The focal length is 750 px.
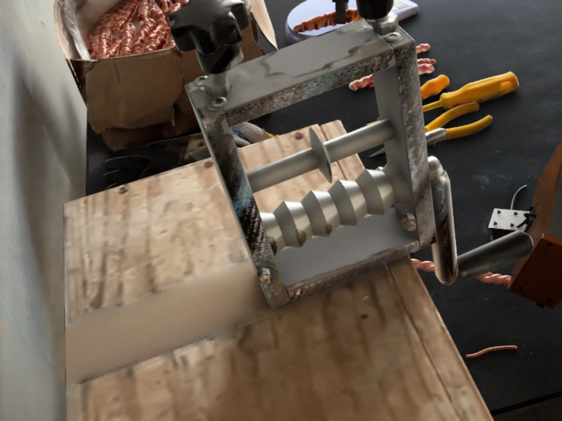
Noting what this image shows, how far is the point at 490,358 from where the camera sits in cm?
77.5

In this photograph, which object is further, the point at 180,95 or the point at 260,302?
the point at 180,95

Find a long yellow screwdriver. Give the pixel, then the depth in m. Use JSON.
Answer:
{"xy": [493, 83], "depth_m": 1.060}

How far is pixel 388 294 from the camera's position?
506 mm

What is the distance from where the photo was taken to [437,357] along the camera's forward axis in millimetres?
465

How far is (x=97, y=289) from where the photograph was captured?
0.566 m

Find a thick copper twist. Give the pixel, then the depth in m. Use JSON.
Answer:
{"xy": [329, 21], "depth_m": 1.202}

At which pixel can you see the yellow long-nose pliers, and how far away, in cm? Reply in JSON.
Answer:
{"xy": [451, 114], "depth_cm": 105.3}

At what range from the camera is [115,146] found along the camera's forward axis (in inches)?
45.82

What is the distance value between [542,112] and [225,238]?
0.631 m

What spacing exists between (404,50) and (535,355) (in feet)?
1.531

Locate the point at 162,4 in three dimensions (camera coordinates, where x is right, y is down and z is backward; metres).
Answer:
(-0.184, -0.320, -1.156)

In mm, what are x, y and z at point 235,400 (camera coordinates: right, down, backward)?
(-29, 120, -470)

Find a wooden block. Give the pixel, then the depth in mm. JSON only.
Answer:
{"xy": [179, 295], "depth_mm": 544}

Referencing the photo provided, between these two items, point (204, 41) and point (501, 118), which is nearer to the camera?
point (204, 41)

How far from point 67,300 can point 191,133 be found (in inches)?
25.04

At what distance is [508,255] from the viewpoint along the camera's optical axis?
566mm

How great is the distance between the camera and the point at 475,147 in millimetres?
1012

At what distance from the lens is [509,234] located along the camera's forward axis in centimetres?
57.6

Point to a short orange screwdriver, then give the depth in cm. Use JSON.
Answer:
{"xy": [437, 86], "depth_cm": 109.9}

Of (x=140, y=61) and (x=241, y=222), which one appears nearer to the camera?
(x=241, y=222)

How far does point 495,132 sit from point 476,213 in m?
0.157
